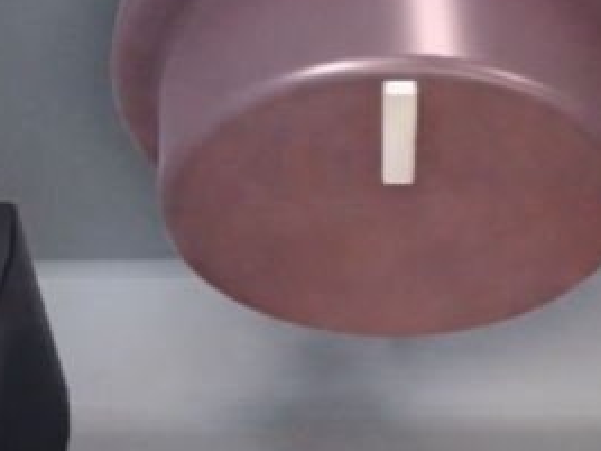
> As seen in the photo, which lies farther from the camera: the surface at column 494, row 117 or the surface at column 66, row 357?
The surface at column 66, row 357 is the more distant one.
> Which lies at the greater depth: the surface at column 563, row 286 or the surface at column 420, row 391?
The surface at column 420, row 391 is the more distant one.
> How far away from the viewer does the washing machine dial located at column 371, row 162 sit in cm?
I'd say 8.3 centimeters.
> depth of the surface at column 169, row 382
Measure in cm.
Looks like 13.2 centimeters.
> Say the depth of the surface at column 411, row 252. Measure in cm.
9.2 centimeters from the camera.
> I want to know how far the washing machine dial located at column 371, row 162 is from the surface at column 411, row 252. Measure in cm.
Straight line: 1.3 centimeters.
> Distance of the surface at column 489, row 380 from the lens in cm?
13.0 centimeters.
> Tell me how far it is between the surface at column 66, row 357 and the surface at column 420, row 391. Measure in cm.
It's about 4.2 centimeters.
